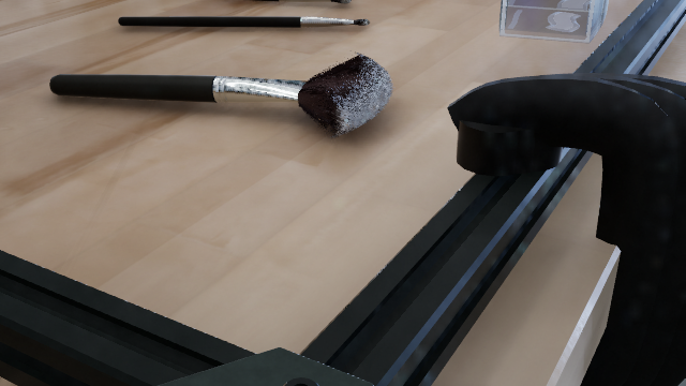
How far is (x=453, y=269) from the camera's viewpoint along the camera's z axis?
179 mm

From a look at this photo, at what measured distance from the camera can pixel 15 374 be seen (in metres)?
0.17

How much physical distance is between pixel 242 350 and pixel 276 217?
93mm

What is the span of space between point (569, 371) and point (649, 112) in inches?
2.93

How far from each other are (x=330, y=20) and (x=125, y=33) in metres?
0.12

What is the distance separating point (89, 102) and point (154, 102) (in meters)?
0.03

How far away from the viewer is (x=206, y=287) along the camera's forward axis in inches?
8.20

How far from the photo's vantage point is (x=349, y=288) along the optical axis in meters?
0.21

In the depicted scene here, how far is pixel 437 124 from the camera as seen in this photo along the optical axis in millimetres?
310

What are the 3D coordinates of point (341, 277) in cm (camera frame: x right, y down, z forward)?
(0.0, 2.4, 21.2)

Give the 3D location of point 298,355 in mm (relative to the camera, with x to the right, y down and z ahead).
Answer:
(-9, 32, 147)

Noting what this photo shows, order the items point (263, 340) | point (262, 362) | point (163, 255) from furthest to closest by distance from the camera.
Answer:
point (163, 255) → point (263, 340) → point (262, 362)

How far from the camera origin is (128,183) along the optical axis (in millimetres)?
265

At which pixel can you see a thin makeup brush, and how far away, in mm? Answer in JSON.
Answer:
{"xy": [261, 24], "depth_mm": 439}

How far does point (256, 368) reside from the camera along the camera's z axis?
14.4cm

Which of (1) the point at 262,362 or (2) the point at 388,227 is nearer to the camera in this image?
(1) the point at 262,362

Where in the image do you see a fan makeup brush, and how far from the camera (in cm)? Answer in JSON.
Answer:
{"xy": [351, 100], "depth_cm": 29.0}

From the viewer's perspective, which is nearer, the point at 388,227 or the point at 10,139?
the point at 388,227

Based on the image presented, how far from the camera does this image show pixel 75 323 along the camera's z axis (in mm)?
169
